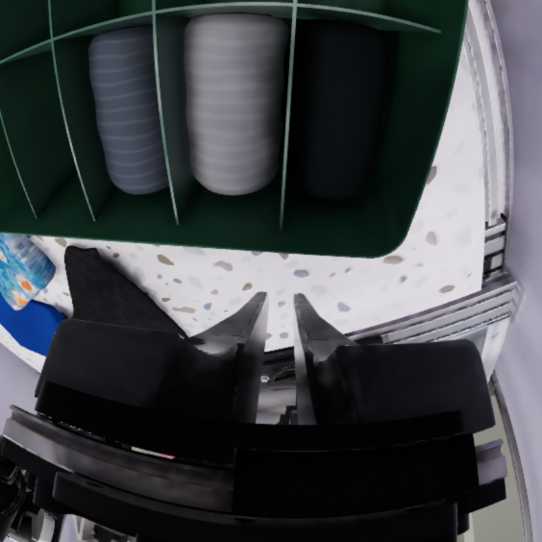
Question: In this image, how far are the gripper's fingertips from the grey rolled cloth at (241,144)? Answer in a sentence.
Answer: The grey rolled cloth at (241,144) sits 0.077 metres from the gripper's fingertips.

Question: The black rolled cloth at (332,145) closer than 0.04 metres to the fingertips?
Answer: no

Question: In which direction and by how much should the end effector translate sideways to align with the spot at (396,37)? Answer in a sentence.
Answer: The left/right displacement of the spot at (396,37) relative to the tool tip is 0.062 metres right.

